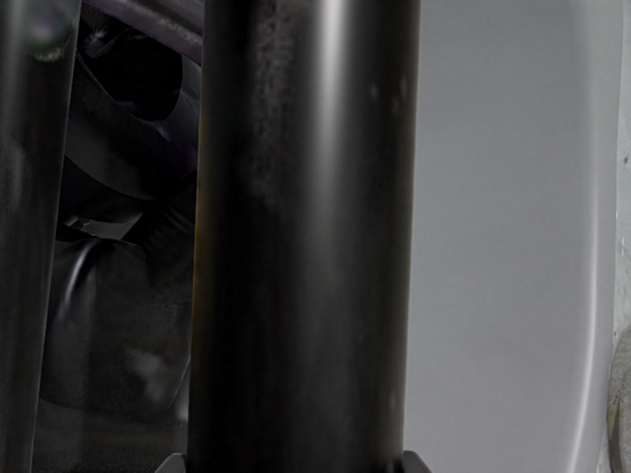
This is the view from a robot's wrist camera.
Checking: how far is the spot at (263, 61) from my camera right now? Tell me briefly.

Estimated at 97 mm.

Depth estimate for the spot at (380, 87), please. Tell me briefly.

Roughly 99 mm.

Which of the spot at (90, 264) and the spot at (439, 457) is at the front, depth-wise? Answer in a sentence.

The spot at (90, 264) is closest.

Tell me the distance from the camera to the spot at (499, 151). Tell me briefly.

390 mm or so.

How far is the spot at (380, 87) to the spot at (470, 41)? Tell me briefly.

Somewhere around 308 mm.

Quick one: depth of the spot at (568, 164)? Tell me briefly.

Around 377 mm.

